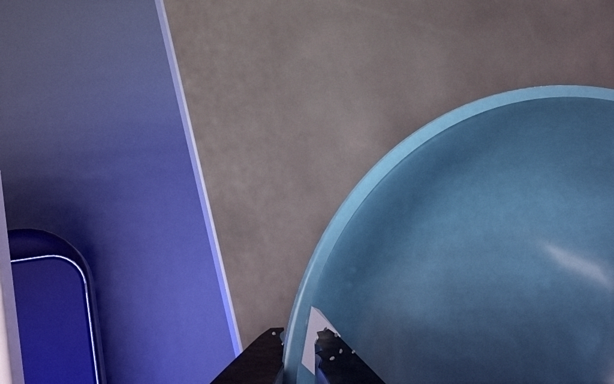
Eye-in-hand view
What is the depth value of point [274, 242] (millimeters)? Maybe 179 millimeters.
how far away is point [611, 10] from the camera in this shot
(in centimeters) 20.9 centimeters.
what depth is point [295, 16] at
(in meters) That's 0.191 meters.
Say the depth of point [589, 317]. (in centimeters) Around 18.1 centimeters.
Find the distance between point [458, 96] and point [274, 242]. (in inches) It comes to 2.6 inches.
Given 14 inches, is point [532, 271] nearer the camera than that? Yes
